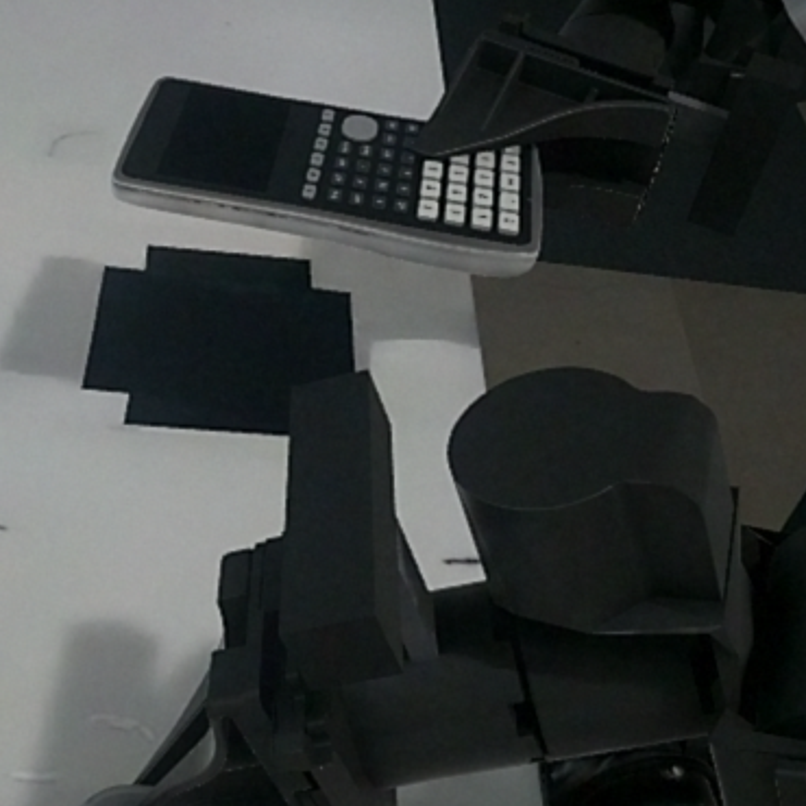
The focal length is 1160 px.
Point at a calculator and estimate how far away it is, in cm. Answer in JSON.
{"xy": [397, 203], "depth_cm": 49.7}
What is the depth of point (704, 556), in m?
0.30
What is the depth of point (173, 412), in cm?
62.7
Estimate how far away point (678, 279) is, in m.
1.99
